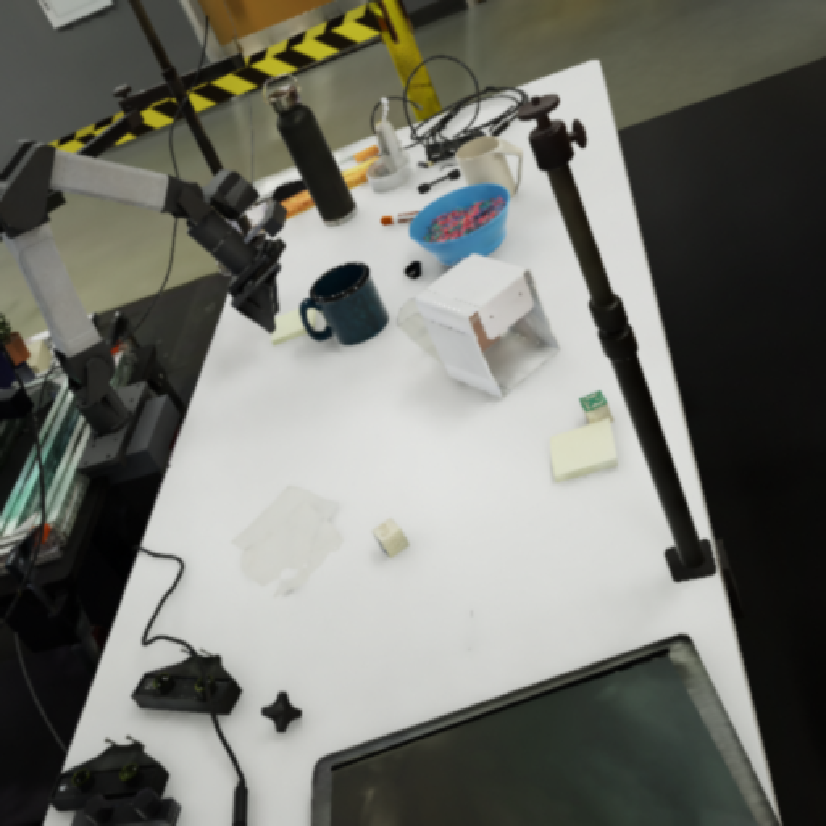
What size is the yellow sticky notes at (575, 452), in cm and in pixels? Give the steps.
True size ≈ 7.6 cm
Edge pixels: (552, 459), (614, 442)
Size in pixels = √((614 − 552)² + (459 − 442)²) = 64 px
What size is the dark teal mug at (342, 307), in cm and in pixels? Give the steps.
True size ≈ 13.1 cm
Edge pixels: (303, 324), (378, 292)
Size in pixels = √((378 − 303)² + (324 − 292)²) = 82 px
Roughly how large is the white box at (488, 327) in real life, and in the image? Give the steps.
True size ≈ 18.0 cm
Edge pixels: (443, 274), (529, 375)
Size in pixels = √((529 − 443)² + (375 − 274)²) = 133 px
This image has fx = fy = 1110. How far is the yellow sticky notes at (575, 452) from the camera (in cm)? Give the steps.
Distance = focal length × true size / size in pixels = 1110 × 7.6 / 64 = 131.8 cm
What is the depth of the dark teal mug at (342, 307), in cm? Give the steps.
Distance = focal length × true size / size in pixels = 1110 × 13.1 / 82 = 177.3 cm
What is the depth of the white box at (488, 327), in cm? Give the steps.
Distance = focal length × true size / size in pixels = 1110 × 18.0 / 133 = 150.2 cm
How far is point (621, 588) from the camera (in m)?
1.16
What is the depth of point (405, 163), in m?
2.18
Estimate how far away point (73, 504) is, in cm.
165.8
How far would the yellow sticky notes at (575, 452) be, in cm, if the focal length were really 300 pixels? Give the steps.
Distance = focal length × true size / size in pixels = 300 × 7.6 / 64 = 35.6 cm
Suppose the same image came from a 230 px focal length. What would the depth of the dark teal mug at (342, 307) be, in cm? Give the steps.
Distance = focal length × true size / size in pixels = 230 × 13.1 / 82 = 36.7 cm
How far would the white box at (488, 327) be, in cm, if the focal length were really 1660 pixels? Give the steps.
Distance = focal length × true size / size in pixels = 1660 × 18.0 / 133 = 224.7 cm
